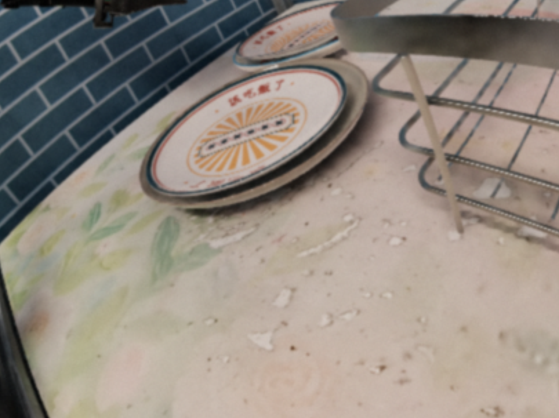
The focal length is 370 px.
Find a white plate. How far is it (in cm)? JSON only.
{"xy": [287, 100], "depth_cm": 32.7}
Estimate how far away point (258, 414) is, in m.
0.138
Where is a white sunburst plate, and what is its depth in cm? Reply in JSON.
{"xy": [287, 37], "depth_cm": 47.6}
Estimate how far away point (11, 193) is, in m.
0.465
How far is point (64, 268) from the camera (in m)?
0.297
